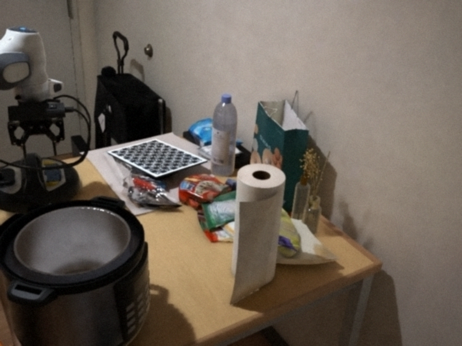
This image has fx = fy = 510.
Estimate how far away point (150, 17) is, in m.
2.298
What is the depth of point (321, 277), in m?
1.266
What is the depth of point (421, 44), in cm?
112.1
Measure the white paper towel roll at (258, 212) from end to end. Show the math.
Physical span ≈ 30.2 cm
Endpoints: (254, 290), (262, 164)
Apparent span = √((262 − 254)² + (290 − 164)²) = 126 px
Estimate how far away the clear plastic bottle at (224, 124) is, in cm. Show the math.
Physical span ≈ 27.4 cm
Endpoints: (221, 176), (226, 93)
Apparent span = √((226 − 221)² + (176 − 93)²) = 83 px
Distance = focal length × physical span ÷ apparent span = 510 × 27.4 ÷ 83 = 168.4 cm
